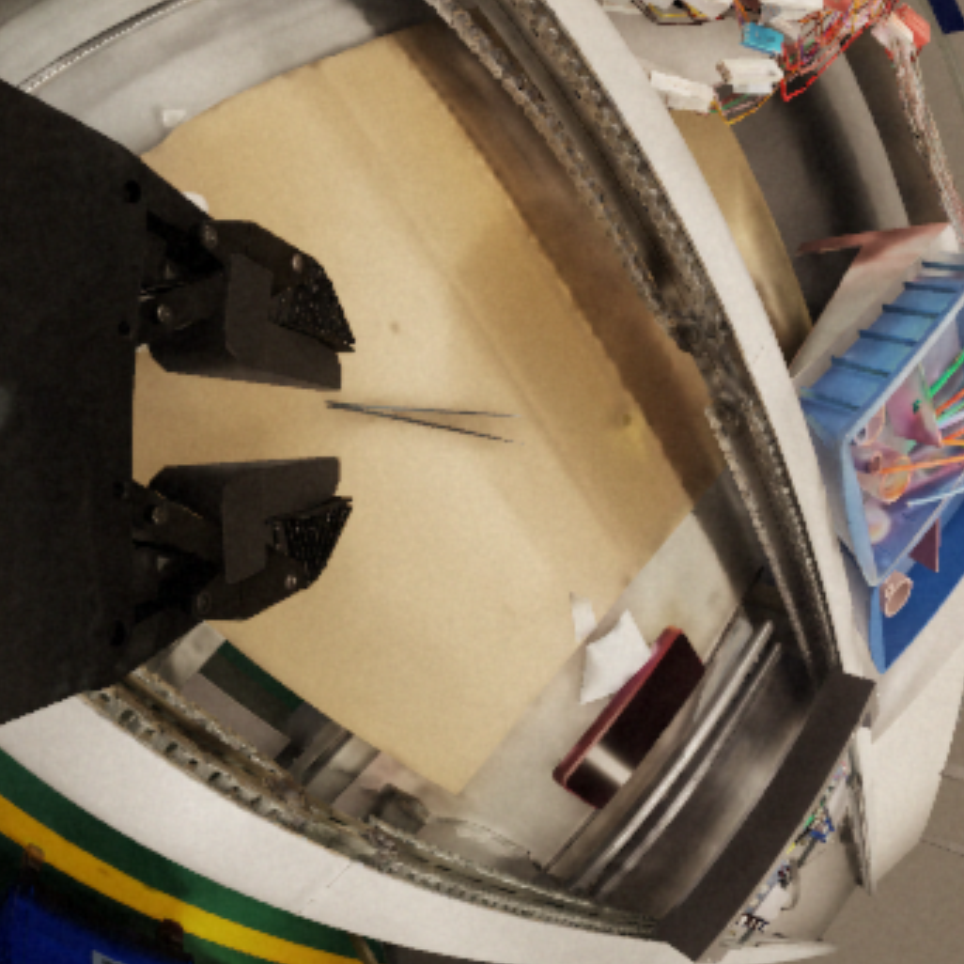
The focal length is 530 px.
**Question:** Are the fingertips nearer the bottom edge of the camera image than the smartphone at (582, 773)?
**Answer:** no

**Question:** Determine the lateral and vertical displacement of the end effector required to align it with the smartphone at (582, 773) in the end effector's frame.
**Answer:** 10.0 centimeters to the right, then 26.5 centimeters down

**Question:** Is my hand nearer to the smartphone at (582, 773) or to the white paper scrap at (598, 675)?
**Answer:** the white paper scrap

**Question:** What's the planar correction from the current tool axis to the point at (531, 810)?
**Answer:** 6.2 centimeters to the right, then 29.7 centimeters down

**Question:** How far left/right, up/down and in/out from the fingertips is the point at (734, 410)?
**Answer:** 18.3 centimeters to the right, then 1.1 centimeters up, then 12.4 centimeters forward

